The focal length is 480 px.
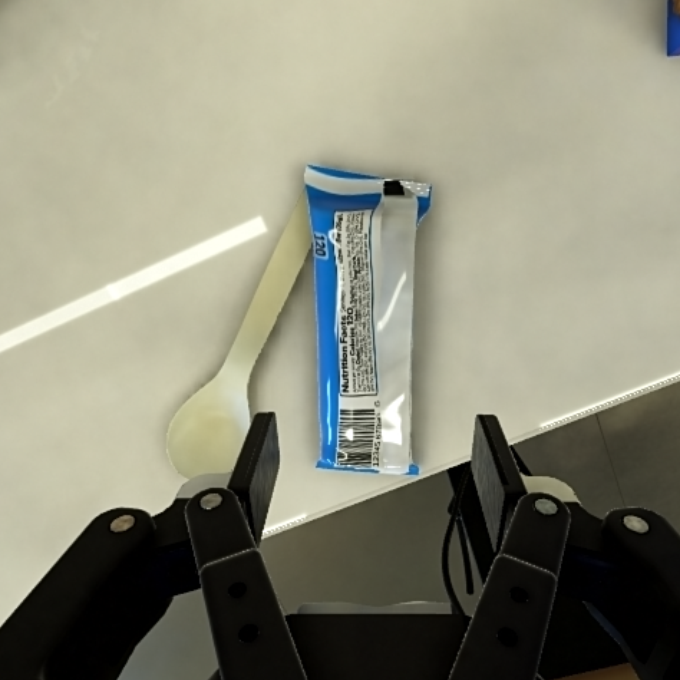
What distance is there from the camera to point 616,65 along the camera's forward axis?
19.4 cm

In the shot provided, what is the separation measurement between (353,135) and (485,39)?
0.202 ft

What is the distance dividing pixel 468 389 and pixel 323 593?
1.214 meters

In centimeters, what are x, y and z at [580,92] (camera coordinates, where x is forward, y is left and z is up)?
(19.7, -9.7, 9.8)

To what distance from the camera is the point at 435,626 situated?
0.083m

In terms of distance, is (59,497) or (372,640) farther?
(59,497)

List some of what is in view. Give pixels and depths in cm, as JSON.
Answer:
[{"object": "wrapped snack bar", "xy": [370, 307], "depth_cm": 19.8}, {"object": "cream spoon", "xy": [204, 423], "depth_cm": 23.3}]

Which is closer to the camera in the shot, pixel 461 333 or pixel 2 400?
pixel 461 333

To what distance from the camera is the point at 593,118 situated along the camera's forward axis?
198mm

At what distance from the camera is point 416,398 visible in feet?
0.741

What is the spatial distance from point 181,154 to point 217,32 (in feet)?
0.154

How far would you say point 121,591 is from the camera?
10.8 centimetres

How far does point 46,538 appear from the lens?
25.3 cm

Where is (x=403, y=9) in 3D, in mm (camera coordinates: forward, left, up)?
(196, -25, 125)

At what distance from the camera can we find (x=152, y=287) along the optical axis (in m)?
0.224

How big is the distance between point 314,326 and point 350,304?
0.030 meters

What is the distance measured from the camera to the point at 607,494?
1.136m

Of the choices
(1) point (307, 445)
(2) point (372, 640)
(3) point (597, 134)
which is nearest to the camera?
(2) point (372, 640)
